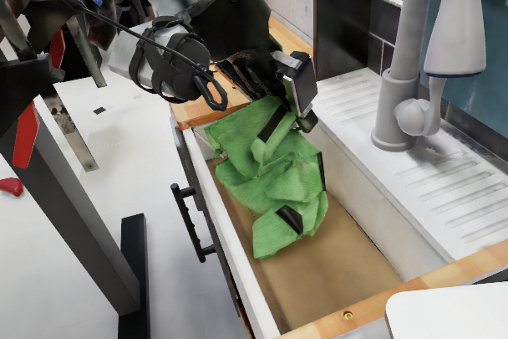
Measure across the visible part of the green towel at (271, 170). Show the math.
Physical size ≈ 15.2 cm
Opposite edges: (242, 108), (302, 235)
Size in pixels = √((302 − 242)² + (235 − 108)²) = 140 px
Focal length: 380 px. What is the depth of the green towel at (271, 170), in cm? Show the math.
Distance = focal length × physical size ÷ size in pixels = 380 × 15.2 ÷ 140 = 41.3 cm
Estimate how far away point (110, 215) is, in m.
1.24
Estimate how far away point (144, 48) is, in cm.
28.1
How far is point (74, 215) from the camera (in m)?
0.69
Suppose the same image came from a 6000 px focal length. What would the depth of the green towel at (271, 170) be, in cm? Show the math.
Distance = focal length × physical size ÷ size in pixels = 6000 × 15.2 ÷ 140 = 651.4 cm
